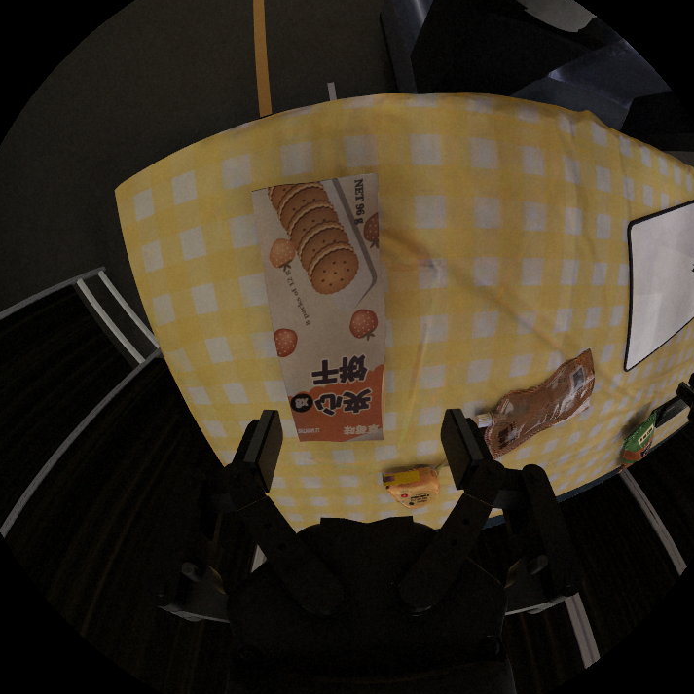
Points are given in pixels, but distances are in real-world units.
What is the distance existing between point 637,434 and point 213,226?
744mm

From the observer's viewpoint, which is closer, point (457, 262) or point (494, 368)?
point (457, 262)

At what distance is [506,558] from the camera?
2.029 feet

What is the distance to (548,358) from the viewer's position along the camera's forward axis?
0.876 ft

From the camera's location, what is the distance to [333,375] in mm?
218

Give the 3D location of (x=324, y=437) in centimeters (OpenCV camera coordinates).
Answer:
(-2.1, 8.4, 24.9)

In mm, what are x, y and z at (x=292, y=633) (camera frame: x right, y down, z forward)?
(-15, 75, 44)

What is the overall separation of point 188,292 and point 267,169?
5.48 inches

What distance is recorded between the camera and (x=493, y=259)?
0.728 feet

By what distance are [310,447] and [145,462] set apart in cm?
60.7

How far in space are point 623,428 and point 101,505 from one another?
118.2cm

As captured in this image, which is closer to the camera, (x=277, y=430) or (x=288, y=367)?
(x=277, y=430)

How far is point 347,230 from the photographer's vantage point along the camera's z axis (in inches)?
6.61

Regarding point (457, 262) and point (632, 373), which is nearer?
point (457, 262)

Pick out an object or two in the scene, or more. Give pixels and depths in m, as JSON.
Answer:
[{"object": "brown packet", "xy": [573, 379], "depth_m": 0.267}, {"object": "biscuit box", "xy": [335, 273], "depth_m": 0.181}, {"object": "whiteboard", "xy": [658, 258], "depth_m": 0.192}, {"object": "orange tape measure", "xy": [417, 488], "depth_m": 0.316}]

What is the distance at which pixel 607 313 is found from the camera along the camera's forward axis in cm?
23.8

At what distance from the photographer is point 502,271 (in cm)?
22.6

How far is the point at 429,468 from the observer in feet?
1.105
